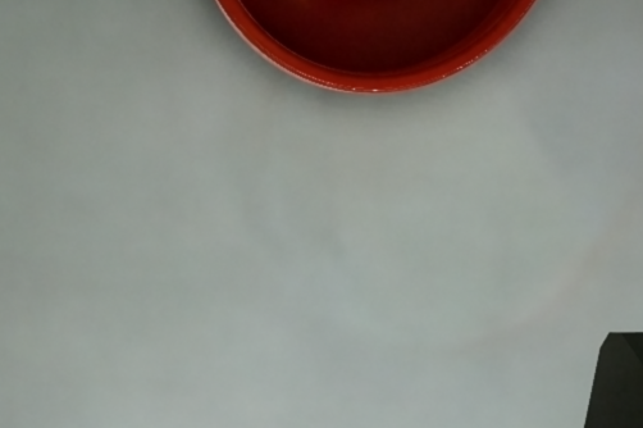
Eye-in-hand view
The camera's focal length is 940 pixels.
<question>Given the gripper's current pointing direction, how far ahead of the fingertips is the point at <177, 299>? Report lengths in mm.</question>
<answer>131 millimetres</answer>
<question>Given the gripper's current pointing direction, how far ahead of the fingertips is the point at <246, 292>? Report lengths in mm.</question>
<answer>131 millimetres</answer>
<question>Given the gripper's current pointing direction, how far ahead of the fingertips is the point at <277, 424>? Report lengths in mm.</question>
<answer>124 millimetres</answer>
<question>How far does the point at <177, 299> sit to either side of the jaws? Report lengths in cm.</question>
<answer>Left: 1.8 centimetres</answer>
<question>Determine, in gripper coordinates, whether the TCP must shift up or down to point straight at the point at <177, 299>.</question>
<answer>Down</answer>
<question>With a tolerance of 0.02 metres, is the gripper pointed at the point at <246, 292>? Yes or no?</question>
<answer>No</answer>
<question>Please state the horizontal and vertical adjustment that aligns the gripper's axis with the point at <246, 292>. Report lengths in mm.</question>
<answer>Left: 2 millimetres, down: 56 millimetres</answer>
